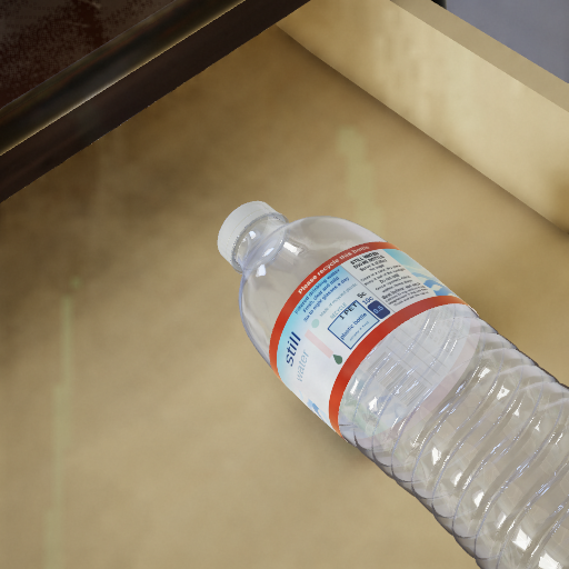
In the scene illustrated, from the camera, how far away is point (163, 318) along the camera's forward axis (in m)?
0.464

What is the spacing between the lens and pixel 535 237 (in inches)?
18.04

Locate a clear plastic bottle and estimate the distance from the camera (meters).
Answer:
[455,400], 0.344 meters

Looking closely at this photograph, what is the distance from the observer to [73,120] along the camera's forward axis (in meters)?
0.416

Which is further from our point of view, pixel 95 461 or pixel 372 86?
pixel 372 86

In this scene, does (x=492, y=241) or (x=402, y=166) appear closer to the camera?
(x=492, y=241)

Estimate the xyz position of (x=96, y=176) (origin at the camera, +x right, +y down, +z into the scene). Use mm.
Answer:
(-89, -51, 522)

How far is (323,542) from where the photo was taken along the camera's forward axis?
1.285 feet

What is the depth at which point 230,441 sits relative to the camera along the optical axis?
42.3 centimetres

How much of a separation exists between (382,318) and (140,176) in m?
0.190

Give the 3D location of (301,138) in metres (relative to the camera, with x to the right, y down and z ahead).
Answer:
(0.008, -0.068, 0.515)

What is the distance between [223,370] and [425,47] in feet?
0.516

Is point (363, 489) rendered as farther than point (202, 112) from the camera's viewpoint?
No

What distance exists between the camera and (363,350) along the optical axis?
36.3cm

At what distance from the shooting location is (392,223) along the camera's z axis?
47.5 centimetres

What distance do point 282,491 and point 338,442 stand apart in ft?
0.092

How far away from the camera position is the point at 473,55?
0.433 m

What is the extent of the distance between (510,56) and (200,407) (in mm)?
182
